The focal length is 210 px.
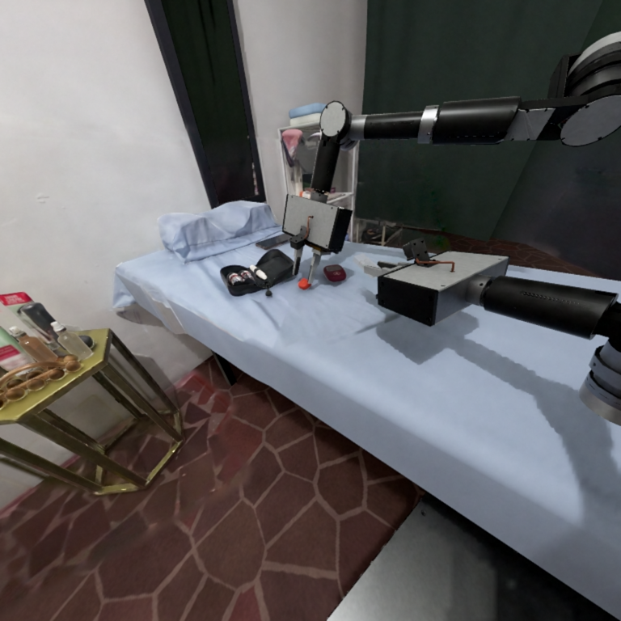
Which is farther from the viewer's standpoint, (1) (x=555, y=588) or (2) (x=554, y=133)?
(1) (x=555, y=588)

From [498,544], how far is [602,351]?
487 millimetres

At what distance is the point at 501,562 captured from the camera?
15.24 inches

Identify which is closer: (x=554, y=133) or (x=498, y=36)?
(x=554, y=133)

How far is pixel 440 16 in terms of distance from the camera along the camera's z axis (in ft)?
4.04

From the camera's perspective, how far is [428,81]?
4.541 ft

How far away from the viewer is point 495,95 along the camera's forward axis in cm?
125.4

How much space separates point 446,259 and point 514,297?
0.11 meters

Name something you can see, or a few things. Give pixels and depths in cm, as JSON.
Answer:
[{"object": "black kit case", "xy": [284, 264], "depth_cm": 62.1}, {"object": "light blue pillow", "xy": [191, 238], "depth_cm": 70.5}, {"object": "hexagonal stand", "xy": [48, 428], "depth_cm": 54.5}, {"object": "wooden roller massager", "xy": [15, 389], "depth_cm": 53.4}, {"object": "translucent bottle", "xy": [64, 340], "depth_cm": 60.2}]

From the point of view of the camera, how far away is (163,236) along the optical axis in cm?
76.4

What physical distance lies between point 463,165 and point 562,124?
5.200 feet

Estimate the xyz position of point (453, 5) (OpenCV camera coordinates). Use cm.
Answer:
(80.8, -172.8, 119.0)

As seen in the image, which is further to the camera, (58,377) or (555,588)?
(58,377)

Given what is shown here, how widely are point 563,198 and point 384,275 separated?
1920 mm

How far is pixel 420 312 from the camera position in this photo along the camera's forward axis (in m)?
0.24

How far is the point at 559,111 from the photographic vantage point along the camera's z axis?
276 millimetres

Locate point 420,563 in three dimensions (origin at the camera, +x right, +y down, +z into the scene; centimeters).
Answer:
(20.6, 47.3, 39.2)

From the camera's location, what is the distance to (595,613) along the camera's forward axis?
34.0 centimetres
